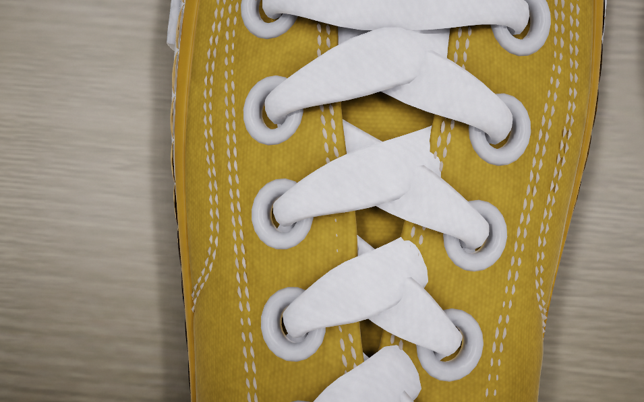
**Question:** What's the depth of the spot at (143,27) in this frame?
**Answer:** 13.8 centimetres.

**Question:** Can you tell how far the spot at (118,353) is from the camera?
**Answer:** 14.2 centimetres.

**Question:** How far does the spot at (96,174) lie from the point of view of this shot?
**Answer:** 14.0 centimetres.

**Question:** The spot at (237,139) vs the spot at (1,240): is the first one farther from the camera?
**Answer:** No.

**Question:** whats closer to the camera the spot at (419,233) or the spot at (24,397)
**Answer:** The spot at (419,233).

